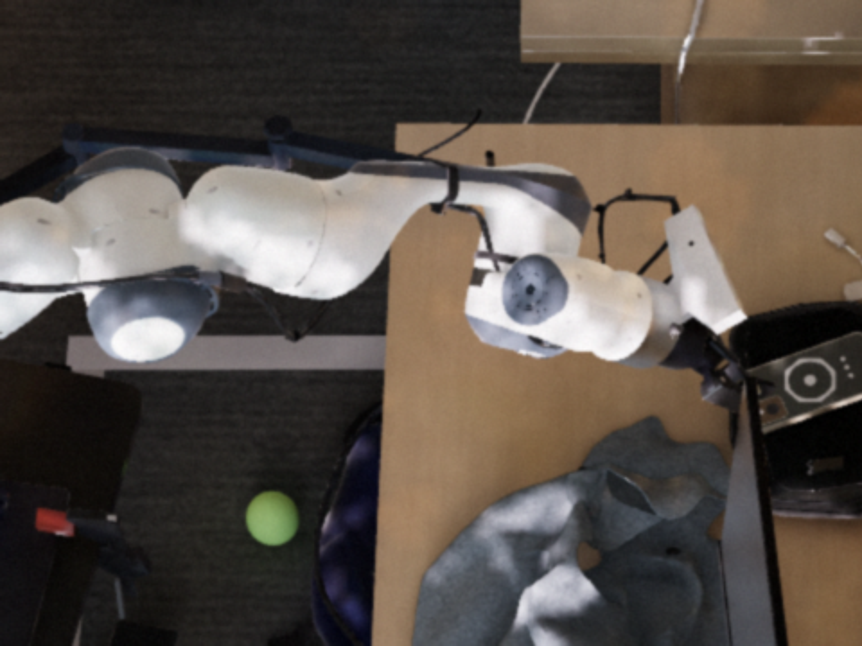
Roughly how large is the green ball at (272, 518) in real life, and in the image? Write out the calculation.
Actual size ≈ 6.8 cm
Edge pixels: (253, 499), (292, 538)
Size in the image = √((292 − 253)² + (538 − 499)²) = 55 px
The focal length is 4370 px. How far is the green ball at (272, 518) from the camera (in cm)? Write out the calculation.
Depth = focal length × actual size / size in the image = 4370 × 6.8 / 55 = 540.3 cm
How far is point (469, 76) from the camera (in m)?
5.708
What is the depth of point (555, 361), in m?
4.638
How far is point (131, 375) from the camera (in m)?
5.480
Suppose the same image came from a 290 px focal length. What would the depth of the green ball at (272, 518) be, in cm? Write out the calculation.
Depth = focal length × actual size / size in the image = 290 × 6.8 / 55 = 35.9 cm
